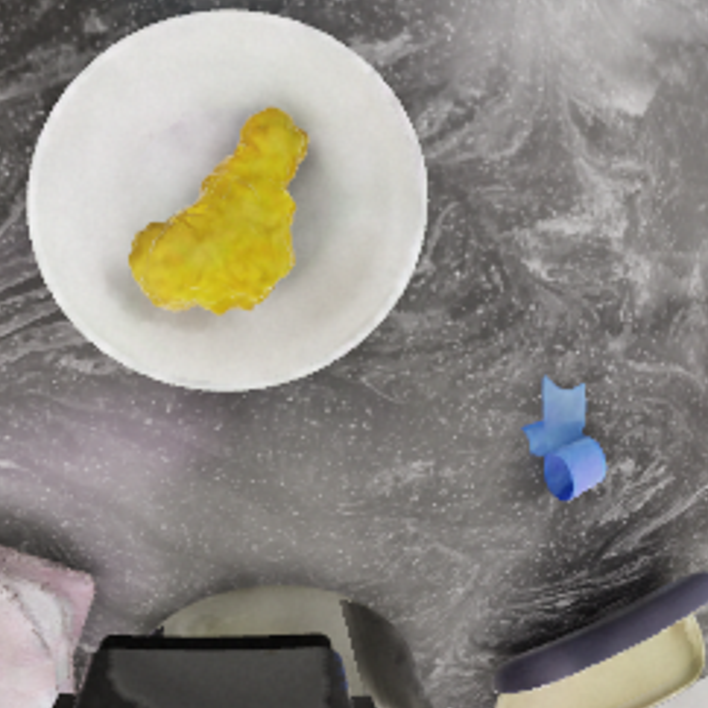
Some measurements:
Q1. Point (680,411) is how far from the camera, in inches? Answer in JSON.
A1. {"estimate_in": 10.5}

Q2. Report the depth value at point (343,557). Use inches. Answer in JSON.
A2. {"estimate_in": 9.6}

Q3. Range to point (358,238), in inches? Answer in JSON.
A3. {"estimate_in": 7.5}

